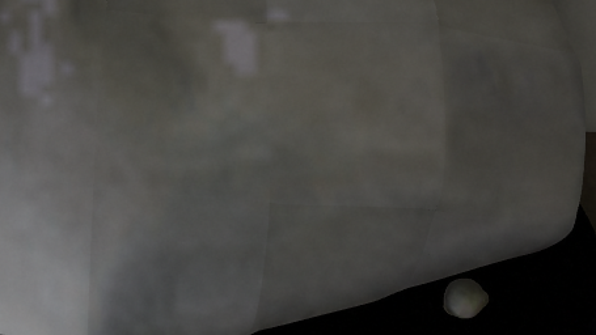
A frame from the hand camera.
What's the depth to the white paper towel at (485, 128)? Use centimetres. Roughly 21.6 cm.
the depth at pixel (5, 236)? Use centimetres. Looks like 20.6 cm.
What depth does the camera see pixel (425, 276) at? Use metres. 0.231 m, roughly.
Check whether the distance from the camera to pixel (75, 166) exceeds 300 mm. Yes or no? no
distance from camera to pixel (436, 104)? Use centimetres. Roughly 21.4 cm.
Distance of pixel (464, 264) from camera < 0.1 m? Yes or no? no
